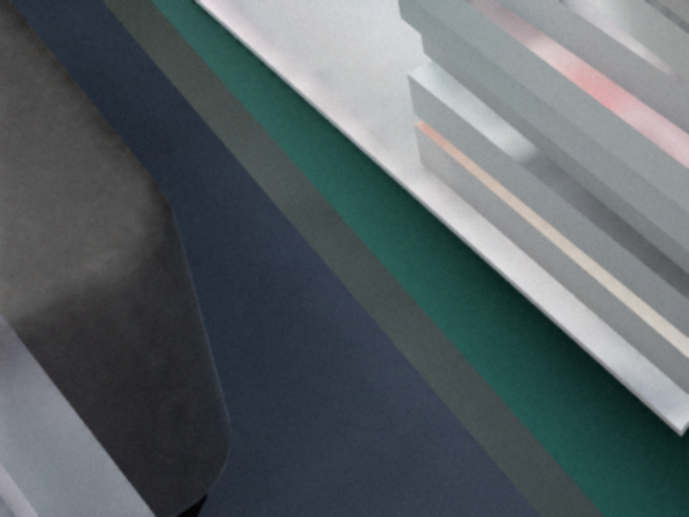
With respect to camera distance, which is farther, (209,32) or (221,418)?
(221,418)

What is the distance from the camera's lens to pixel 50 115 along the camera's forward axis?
1.479m

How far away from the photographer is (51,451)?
1.047 meters

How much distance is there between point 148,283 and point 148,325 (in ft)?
0.088

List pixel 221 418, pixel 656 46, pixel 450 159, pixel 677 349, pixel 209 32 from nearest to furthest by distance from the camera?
pixel 656 46, pixel 677 349, pixel 450 159, pixel 209 32, pixel 221 418

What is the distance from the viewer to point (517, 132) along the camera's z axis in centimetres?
58.8

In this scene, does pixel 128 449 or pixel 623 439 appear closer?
pixel 623 439

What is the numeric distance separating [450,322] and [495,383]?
0.075 feet

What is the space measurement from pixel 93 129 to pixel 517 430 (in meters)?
0.924

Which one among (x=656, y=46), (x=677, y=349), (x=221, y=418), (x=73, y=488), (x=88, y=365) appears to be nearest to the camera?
(x=656, y=46)

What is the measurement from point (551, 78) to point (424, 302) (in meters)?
0.076

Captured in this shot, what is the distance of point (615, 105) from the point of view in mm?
525

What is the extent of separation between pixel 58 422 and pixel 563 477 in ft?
1.750

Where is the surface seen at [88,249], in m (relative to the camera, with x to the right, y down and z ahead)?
(-0.139, -0.005, 1.389)

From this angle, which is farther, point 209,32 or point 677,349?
point 209,32

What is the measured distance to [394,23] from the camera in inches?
26.29

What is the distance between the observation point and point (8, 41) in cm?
153.7

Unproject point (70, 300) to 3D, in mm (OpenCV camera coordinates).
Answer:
(-147, 23, 1375)

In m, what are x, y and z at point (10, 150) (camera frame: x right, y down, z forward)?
(-0.191, -0.062, 1.462)

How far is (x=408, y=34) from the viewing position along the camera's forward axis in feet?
2.177

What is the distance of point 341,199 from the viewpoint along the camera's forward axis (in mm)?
624

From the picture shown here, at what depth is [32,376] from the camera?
1081mm

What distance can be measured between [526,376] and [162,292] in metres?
0.850
